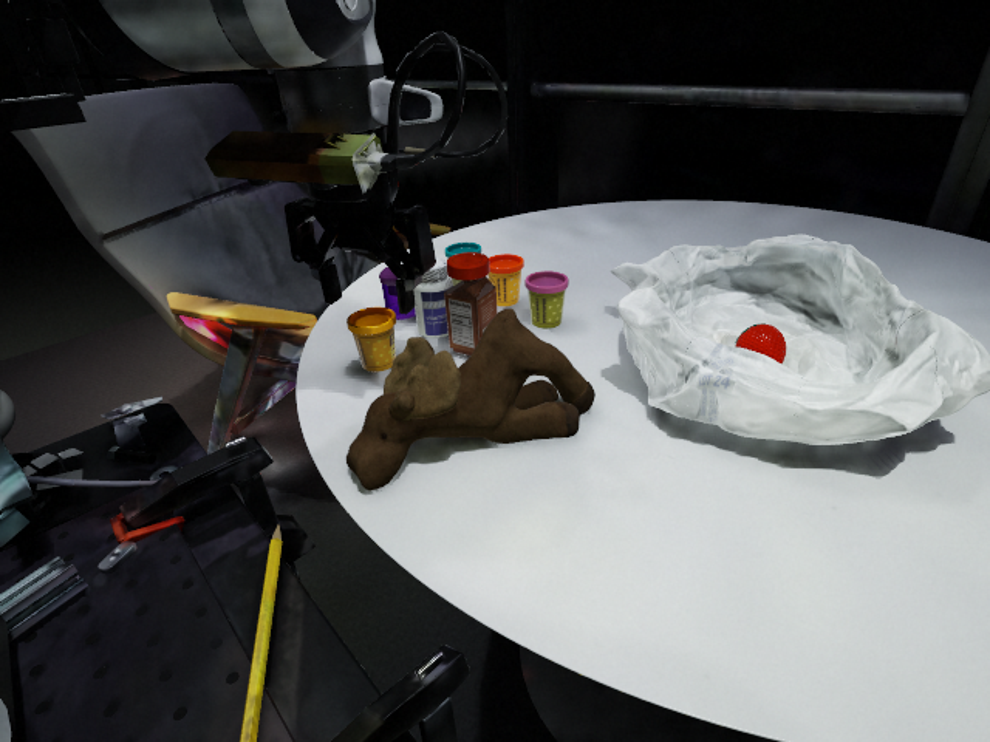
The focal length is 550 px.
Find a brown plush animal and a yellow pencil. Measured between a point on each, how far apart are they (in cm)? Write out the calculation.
Brown plush animal: pixel (477, 405), depth ≈ 44.9 cm
Yellow pencil: pixel (248, 719), depth ≈ 25.9 cm
Gap in the image plane ≈ 16.9 cm
Depth gap = 44.9 - 25.9 = 19.0 cm
Distance = sqrt(gap in the image plane^2 + depth gap^2) = sqrt(16.9^2 + 19.0^2) = 25.4 cm
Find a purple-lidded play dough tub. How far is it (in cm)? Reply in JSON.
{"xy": [545, 305], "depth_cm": 63.9}
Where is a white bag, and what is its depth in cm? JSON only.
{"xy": [839, 357], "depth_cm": 55.6}
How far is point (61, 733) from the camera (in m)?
0.265
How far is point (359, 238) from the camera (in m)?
0.523
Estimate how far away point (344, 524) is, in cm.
138.6
